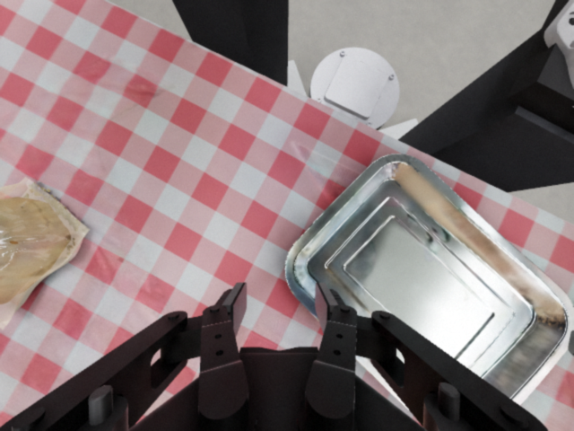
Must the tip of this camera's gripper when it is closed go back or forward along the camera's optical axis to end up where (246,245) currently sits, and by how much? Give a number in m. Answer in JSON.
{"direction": "forward", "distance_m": 0.058}

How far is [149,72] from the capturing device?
211mm

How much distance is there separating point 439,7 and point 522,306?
4.931 feet

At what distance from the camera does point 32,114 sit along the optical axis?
208 millimetres

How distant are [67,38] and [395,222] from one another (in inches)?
16.06

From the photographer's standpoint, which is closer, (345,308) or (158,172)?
(345,308)

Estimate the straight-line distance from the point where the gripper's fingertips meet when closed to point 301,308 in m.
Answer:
0.068

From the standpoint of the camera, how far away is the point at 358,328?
96 mm

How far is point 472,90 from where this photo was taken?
0.319m

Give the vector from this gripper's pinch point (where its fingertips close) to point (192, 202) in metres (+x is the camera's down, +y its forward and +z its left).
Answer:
(-0.074, 0.060, 0.095)

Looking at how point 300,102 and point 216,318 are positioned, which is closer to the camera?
point 216,318

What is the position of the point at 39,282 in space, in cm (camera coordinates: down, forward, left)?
(6.8, 19.8, 25.3)

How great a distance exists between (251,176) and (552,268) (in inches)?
12.97

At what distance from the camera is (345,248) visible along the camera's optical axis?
199 mm

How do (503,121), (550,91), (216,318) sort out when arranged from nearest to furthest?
(216,318) < (550,91) < (503,121)

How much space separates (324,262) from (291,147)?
126 mm

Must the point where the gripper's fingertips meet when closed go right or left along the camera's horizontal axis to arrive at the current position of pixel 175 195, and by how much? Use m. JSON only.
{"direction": "left", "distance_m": 0.113}

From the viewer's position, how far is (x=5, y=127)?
0.207 meters

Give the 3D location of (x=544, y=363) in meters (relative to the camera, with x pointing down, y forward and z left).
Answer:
(0.137, 0.180, -0.239)

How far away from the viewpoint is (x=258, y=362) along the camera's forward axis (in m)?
0.069

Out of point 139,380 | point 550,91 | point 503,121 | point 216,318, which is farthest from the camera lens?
point 503,121

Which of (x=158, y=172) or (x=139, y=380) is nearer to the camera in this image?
(x=139, y=380)

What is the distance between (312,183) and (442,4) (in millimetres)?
1519

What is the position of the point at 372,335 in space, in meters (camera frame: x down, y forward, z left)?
(0.058, 0.094, -0.041)

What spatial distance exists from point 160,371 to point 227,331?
1.65 inches

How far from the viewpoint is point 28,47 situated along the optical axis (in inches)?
8.35

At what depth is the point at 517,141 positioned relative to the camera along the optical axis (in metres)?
0.241
